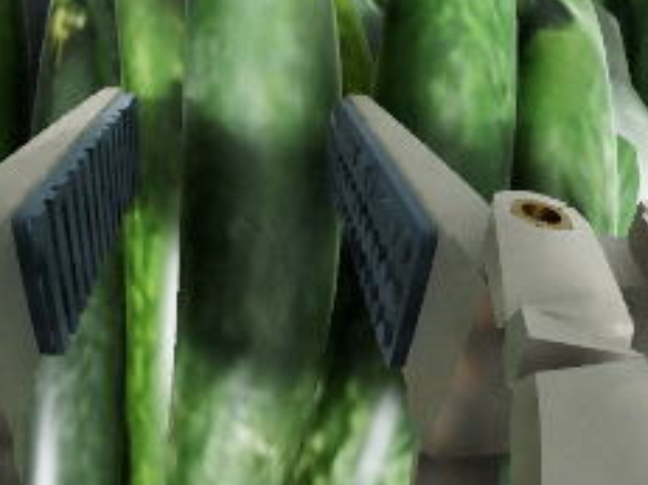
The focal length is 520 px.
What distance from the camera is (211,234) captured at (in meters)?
0.103

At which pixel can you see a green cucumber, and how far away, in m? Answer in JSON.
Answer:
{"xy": [225, 360], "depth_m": 0.105}

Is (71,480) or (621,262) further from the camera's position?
(71,480)

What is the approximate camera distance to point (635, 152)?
13.5 centimetres

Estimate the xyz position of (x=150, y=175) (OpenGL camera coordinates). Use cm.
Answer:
(-4.5, 1.8, -13.0)

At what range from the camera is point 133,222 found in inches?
5.26

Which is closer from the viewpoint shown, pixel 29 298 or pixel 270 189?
pixel 29 298

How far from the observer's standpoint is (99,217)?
0.229ft

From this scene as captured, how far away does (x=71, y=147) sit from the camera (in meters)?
0.063

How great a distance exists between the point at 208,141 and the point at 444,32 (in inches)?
2.39

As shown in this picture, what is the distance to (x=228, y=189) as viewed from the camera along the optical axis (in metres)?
0.100

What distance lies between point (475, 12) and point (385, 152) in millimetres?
66

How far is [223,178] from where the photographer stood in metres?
0.101

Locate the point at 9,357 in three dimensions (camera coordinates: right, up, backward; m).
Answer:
(-0.032, -0.012, -0.045)

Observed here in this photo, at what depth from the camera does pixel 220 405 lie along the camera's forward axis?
0.350ft

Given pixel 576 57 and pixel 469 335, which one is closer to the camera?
pixel 469 335

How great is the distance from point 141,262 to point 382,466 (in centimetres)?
8.0

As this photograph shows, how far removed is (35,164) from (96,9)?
12.2 centimetres
